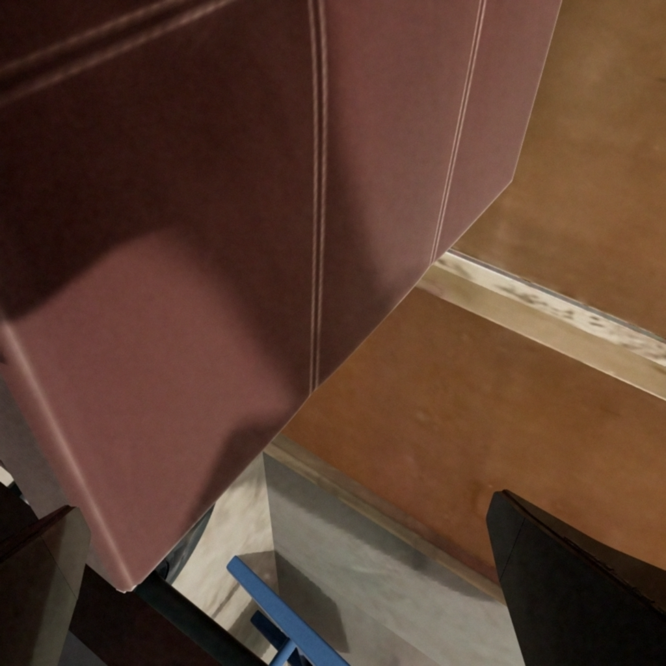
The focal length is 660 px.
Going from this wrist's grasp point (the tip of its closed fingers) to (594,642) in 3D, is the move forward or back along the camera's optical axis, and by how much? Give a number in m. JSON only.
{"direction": "back", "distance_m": 0.041}

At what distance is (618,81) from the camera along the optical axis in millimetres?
449

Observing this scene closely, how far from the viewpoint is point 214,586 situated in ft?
4.14

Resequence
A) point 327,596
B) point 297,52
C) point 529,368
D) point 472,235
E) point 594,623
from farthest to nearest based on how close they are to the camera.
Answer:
point 327,596 > point 529,368 > point 472,235 > point 297,52 > point 594,623

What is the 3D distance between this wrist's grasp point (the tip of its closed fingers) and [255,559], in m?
1.33

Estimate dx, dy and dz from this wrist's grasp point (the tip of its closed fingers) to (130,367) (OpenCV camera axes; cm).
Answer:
(-5.4, -2.2, 6.8)

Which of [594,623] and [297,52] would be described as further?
[297,52]

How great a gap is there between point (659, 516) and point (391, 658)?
939mm

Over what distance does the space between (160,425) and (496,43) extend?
25.5 centimetres

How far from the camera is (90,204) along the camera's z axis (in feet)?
0.53

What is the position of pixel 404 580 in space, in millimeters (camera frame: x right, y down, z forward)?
(126, 433, 1147)

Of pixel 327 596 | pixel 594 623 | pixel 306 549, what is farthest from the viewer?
pixel 327 596

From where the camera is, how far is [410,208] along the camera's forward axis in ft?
1.12

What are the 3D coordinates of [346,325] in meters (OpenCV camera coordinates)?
(0.007, -0.004, 0.343)

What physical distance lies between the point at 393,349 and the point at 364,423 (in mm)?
174

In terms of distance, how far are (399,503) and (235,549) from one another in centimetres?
43.6

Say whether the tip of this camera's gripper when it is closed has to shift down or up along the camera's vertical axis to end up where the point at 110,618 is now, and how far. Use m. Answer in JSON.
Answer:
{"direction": "down", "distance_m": 0.113}

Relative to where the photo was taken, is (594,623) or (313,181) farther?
(313,181)

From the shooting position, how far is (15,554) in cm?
10.8

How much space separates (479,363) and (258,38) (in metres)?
0.56

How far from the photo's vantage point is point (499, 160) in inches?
17.31

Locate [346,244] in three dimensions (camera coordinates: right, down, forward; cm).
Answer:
(0.6, -4.0, 29.7)

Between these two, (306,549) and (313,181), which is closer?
(313,181)

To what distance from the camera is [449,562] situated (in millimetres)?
961

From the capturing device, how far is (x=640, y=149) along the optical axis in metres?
0.47

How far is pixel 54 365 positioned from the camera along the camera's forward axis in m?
0.18

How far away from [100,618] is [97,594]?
0.063ft
